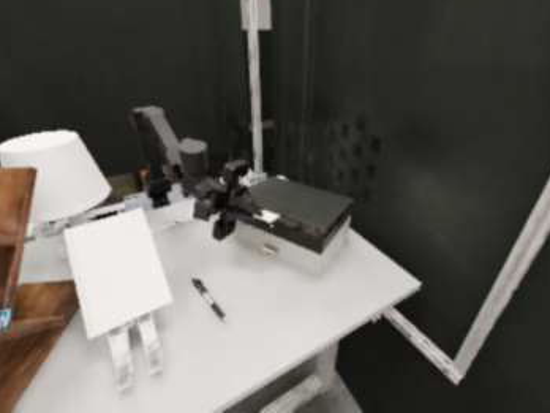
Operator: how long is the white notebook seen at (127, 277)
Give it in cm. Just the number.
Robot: 18.7
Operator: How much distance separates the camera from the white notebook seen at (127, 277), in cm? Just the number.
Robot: 47.5
